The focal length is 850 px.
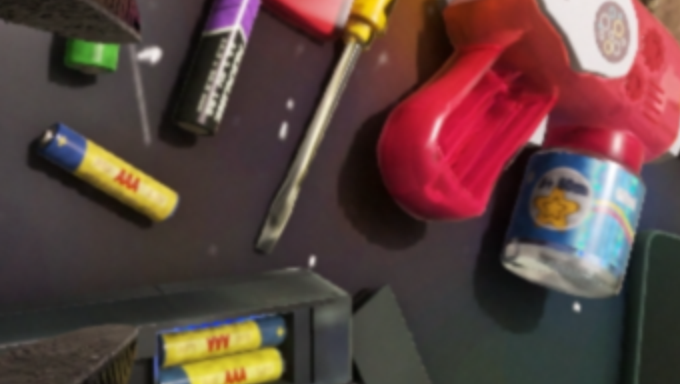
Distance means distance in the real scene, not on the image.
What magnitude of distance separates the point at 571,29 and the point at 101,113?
0.176m

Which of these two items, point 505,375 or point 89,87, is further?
point 505,375

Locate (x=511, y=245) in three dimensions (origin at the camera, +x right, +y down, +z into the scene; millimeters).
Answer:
(73, 23, 361)

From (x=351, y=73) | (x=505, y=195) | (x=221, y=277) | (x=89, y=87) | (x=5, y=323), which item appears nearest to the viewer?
(x=5, y=323)

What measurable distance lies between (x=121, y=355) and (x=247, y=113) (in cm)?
13.1

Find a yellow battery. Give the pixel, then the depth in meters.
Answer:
(73, 145), 0.248 meters

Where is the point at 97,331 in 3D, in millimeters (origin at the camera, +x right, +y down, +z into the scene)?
(-53, 30, 194)

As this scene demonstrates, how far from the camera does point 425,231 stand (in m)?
0.352

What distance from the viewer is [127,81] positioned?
0.884ft

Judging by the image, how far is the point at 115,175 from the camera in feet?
0.841

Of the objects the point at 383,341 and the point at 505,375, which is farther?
the point at 505,375

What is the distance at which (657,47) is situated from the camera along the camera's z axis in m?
0.369

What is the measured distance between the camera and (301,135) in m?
0.311

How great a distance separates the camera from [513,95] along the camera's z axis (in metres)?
0.342

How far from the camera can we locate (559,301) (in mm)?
410

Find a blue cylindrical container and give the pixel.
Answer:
(573, 251)

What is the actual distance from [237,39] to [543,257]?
15.6 cm

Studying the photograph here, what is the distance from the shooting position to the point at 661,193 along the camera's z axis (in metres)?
0.470

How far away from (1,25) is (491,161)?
0.180 meters
